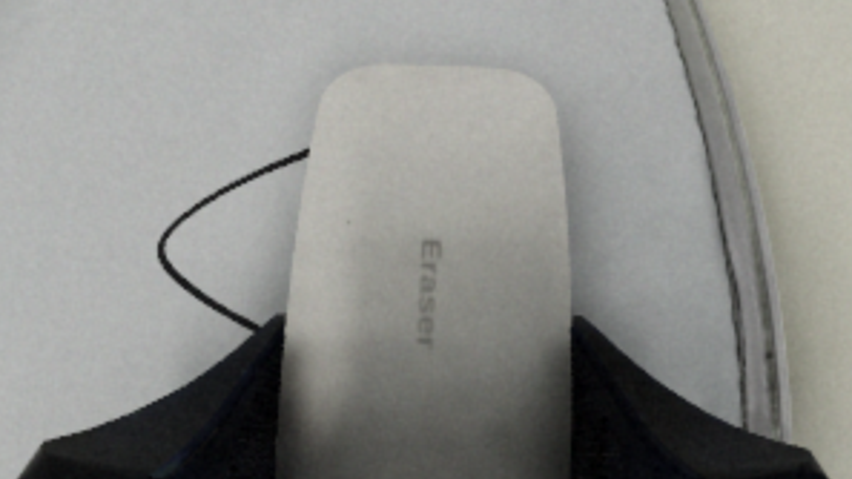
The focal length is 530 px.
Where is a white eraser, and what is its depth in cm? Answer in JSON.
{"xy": [474, 411], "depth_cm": 10.0}
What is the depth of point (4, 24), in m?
0.188
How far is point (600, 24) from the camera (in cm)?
17.7
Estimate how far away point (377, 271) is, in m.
0.109
